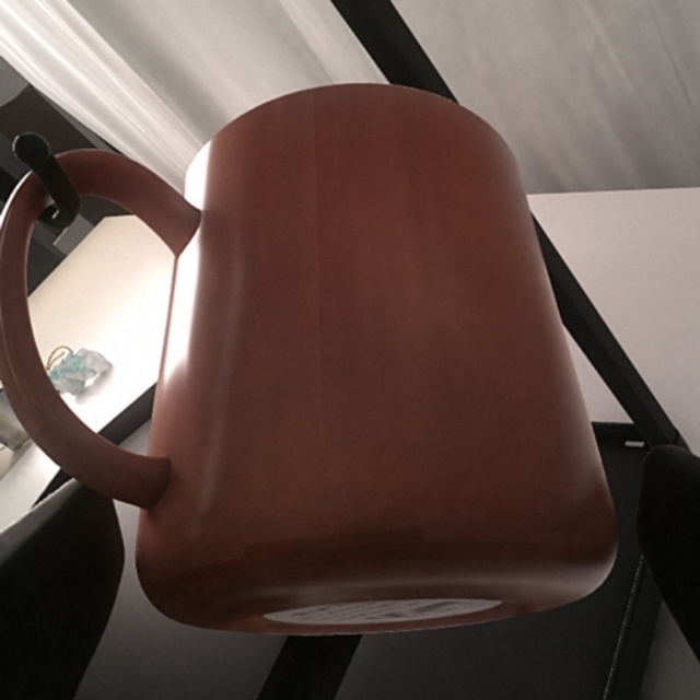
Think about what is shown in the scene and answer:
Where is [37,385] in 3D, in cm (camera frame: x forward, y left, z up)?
(9.2, 4.5, -0.5)

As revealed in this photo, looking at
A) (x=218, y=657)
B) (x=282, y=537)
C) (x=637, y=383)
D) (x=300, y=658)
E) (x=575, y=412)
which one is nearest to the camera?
(x=282, y=537)

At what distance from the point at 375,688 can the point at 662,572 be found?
25.5 centimetres

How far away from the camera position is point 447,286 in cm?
10.0

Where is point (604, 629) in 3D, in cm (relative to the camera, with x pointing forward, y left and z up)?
(27.1, -10.8, -11.8)

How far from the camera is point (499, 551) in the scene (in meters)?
0.084

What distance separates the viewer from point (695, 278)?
37.8cm

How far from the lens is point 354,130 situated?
115mm

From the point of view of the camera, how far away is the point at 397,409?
3.43 inches

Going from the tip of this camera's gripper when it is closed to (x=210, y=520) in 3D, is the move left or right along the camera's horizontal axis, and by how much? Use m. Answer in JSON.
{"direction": "left", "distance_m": 0.023}

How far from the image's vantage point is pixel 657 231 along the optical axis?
1.386 feet

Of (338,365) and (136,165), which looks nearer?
(338,365)

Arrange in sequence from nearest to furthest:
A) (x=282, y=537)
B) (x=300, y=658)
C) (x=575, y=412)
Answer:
1. (x=282, y=537)
2. (x=575, y=412)
3. (x=300, y=658)

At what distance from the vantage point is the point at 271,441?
0.288 ft

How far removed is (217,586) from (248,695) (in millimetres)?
94

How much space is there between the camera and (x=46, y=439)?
9.3cm

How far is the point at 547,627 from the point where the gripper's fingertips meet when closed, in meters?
0.210

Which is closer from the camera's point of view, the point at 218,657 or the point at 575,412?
the point at 575,412

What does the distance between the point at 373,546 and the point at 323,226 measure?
5.1 centimetres

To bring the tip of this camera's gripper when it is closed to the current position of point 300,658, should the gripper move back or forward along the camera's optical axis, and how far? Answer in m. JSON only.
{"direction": "forward", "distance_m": 0.031}

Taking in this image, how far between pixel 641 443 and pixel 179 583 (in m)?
0.297

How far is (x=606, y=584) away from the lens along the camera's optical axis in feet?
0.928

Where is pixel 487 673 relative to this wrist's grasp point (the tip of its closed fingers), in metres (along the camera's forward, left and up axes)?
(0.172, -0.058, -0.119)

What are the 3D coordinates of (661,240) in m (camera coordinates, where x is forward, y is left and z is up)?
(0.415, -0.201, 0.071)

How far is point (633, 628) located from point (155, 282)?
1.078m

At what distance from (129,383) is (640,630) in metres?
0.793

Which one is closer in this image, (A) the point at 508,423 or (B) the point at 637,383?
(A) the point at 508,423
